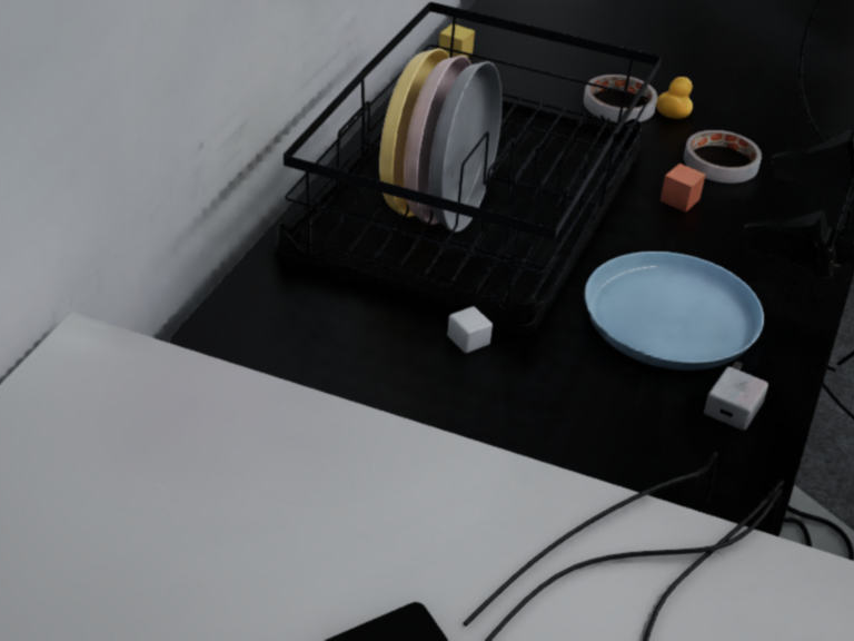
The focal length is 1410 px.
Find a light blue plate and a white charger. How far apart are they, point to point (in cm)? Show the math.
Light blue plate: pixel (675, 332), depth ≈ 144.2 cm
White charger: pixel (737, 404), depth ≈ 132.6 cm
Gap in the image plane ≈ 7.7 cm
Depth gap = 144.2 − 132.6 = 11.6 cm
Straight-line distance = √(gap in the image plane² + depth gap²) = √(7.7² + 11.6²) = 13.9 cm
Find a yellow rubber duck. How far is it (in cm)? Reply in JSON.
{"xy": [669, 104], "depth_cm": 177.0}
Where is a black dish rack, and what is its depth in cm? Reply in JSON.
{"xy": [513, 233], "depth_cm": 154.9}
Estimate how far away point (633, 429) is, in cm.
133.0
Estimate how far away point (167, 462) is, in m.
1.132
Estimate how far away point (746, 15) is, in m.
2.036
